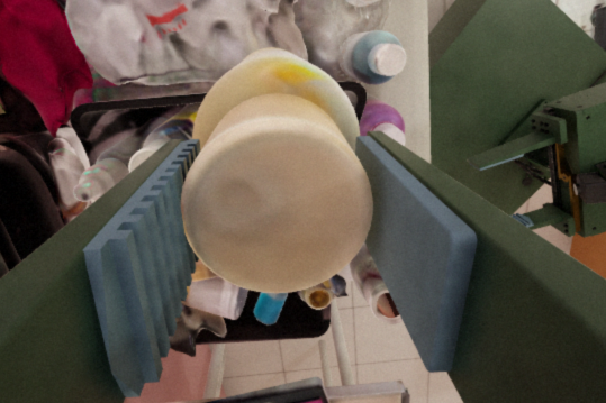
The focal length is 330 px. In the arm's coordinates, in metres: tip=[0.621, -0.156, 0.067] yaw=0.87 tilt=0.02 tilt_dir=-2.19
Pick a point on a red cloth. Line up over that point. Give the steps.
Red cloth: at (44, 55)
Spot straight below the gripper: (277, 168)
Gap right in the image ≈ -0.254 m
Gap up in the image ≈ 0.030 m
Image right, in the arm's axes = (cos(yaw), sin(yaw)) = (cos(0.87), sin(0.87)) = (0.645, 0.764)
Image up, in the arm's axes = (-sin(yaw), cos(yaw)) = (-0.764, 0.645)
Move = gap right × image right + gap up × image up = -0.254 × (0.645, 0.764) + 0.030 × (-0.764, 0.645) = (-0.187, -0.175) m
Goal = tip + move = (0.621, -0.156) + (-0.187, -0.175) = (0.434, -0.331) m
Distance to move = √((-0.187)² + (-0.175)²) = 0.256 m
Lined up before the move (within 0.02 m)? 0.256 ≥ 0.02, so no
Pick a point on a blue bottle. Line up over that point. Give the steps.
Blue bottle: at (365, 43)
Spot straight below the gripper: (277, 168)
Gap right in the image ≈ 0.093 m
Gap up in the image ≈ 0.031 m
Image right, in the arm's axes = (cos(yaw), sin(yaw)) = (cos(0.87), sin(0.87)) = (0.645, 0.764)
Image up, in the arm's axes = (-sin(yaw), cos(yaw)) = (-0.764, 0.645)
Move = gap right × image right + gap up × image up = 0.093 × (0.645, 0.764) + 0.031 × (-0.764, 0.645) = (0.036, 0.091) m
Goal = tip + move = (0.621, -0.156) + (0.036, 0.091) = (0.657, -0.065) m
Distance to move = √(0.036² + 0.091²) = 0.098 m
Lined up before the move (within 0.02 m)? 0.098 ≥ 0.02, so no
